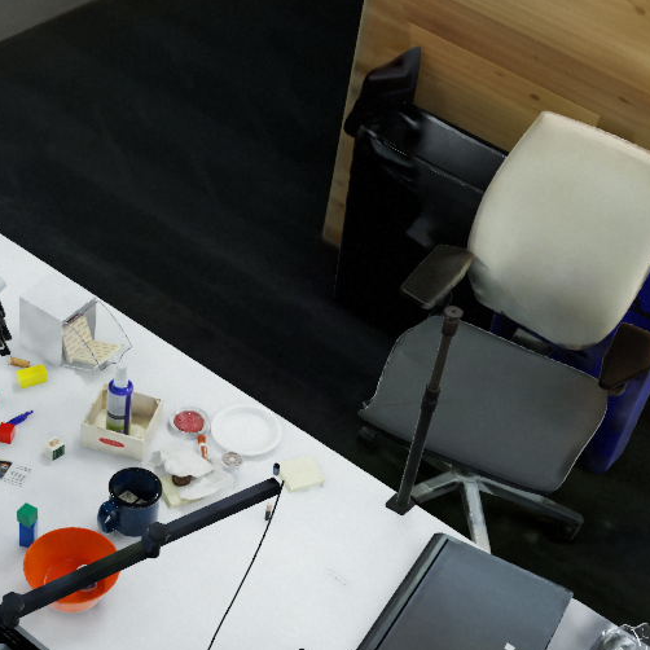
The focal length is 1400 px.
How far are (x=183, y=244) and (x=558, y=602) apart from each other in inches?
91.57

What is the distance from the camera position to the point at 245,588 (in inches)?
104.49

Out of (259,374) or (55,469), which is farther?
(259,374)

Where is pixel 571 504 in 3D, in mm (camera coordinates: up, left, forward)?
(-516, -710, 4026)

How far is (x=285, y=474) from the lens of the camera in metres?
2.88

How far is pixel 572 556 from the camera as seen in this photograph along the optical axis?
12.719 feet

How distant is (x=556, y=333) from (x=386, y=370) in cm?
47.7

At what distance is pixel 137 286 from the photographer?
4.48 metres

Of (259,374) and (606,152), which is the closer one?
(606,152)

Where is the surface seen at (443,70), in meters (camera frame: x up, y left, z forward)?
(0.759, -0.354, 4.176)

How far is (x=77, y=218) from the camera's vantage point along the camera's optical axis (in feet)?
15.42

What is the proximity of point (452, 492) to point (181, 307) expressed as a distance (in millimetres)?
1119

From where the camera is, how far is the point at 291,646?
2.57 meters

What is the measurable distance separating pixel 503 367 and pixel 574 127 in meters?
0.64

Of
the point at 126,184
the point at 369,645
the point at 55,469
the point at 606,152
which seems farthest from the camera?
the point at 126,184

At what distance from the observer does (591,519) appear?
3991mm

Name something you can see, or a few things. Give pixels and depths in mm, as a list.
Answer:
- small picture card (4,470): 2787 mm
- chair (585,262): 3544 mm
- wooden box (105,442): 2848 mm
- white box (49,325): 2976 mm
- dark blue mug (119,510): 2665 mm
- crumpled white tissue (210,469): 2830 mm

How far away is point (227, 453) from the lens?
2.85 metres
